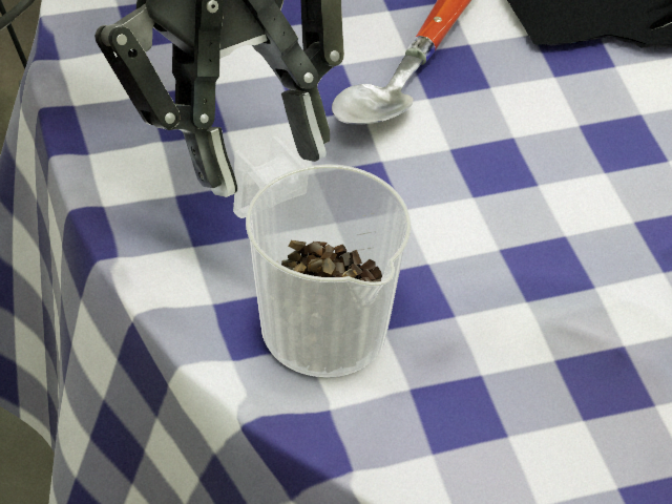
Query: The red handled spoon at (366, 109) is how far from the camera?
Result: 4 ft
Query: When you look at this picture and think about how far things are from the camera, which would you say is nearer, point (519, 78) or point (310, 416)?
Result: point (310, 416)
Query: Order point (12, 350) and the clear measuring cup at (329, 205) by distance to the camera: which is closest?
Result: the clear measuring cup at (329, 205)
Query: How far away from the viewer does point (41, 127) sit?
Result: 4 ft
Query: From where this photo was taken, how far away is point (637, 286)?
Result: 4 ft
